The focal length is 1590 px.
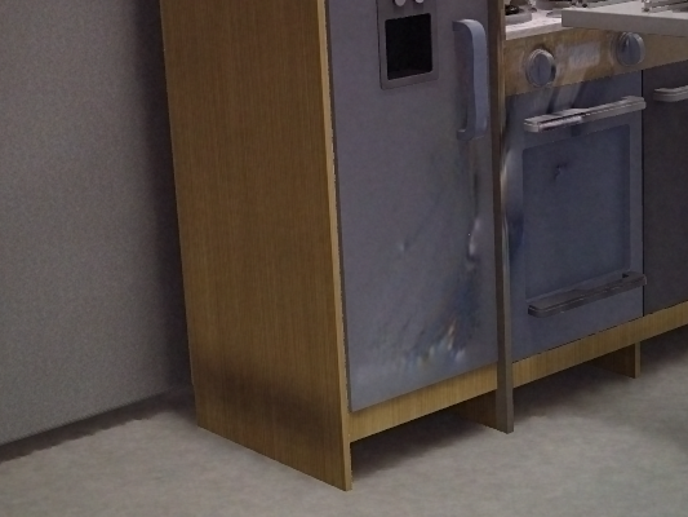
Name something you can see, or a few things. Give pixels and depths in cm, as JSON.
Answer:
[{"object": "oven door", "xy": [549, 180], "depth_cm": 239.1}, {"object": "panel knob", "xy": [542, 70], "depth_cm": 230.2}, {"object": "gray fridge door", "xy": [445, 328], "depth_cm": 230.5}]

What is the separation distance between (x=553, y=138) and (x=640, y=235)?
274 mm

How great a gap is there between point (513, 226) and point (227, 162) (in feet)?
1.407

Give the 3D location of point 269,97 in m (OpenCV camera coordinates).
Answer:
(-0.102, -0.220, 2.177)

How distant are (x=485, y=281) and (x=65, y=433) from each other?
71.3 cm

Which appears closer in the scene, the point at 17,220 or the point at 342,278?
the point at 342,278

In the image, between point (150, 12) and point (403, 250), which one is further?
point (150, 12)

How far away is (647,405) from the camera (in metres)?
2.492

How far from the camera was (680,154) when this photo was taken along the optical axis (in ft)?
8.405

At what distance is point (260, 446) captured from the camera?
238.2 cm

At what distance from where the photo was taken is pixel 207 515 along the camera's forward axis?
2.186 meters

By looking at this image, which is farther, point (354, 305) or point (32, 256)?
point (32, 256)

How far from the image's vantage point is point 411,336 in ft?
7.425

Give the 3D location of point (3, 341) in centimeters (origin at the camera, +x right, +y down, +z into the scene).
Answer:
(-50.6, 12.4, 236.0)

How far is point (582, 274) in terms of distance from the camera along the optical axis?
247.8cm

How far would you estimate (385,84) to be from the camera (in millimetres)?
2146

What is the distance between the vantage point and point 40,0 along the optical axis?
230.3cm

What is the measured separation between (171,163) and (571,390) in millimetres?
738
